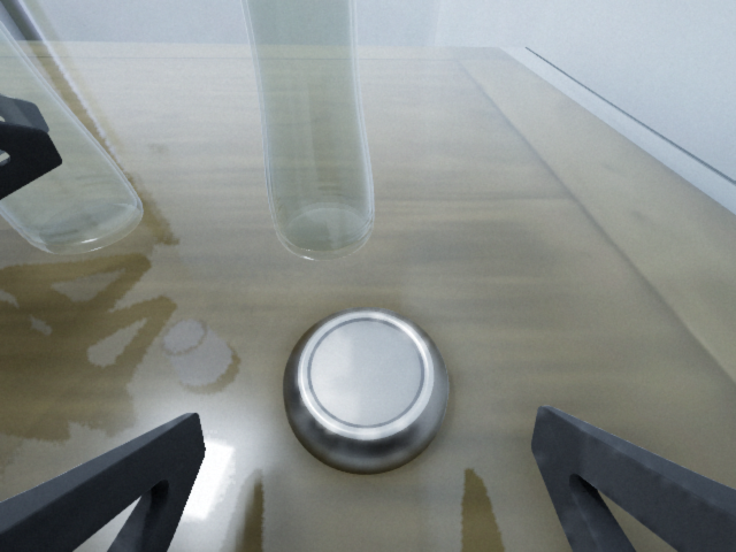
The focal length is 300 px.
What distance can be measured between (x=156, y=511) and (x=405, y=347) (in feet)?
0.271

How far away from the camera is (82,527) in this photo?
0.158 ft

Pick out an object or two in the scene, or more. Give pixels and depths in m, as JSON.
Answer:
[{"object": "glass container", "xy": [319, 168], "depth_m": 0.128}]

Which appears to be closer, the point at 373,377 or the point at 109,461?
the point at 109,461

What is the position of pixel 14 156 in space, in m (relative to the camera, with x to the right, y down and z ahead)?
(-0.147, -0.049, 0.125)

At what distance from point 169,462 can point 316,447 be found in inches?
1.67

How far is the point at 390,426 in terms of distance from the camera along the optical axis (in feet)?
0.318

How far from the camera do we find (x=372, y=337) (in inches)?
4.74

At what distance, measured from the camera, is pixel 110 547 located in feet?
0.198

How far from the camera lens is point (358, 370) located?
111 millimetres

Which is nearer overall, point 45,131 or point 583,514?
point 583,514

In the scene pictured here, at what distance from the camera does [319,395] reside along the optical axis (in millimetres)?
105

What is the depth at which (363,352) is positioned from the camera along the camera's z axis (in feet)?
0.380

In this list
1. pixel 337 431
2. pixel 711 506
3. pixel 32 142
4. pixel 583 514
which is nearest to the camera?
pixel 711 506

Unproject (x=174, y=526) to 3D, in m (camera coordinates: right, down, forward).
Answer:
(-0.044, 0.057, 0.069)

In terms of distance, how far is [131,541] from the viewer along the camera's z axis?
0.061m

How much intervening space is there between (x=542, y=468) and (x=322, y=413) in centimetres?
6.3
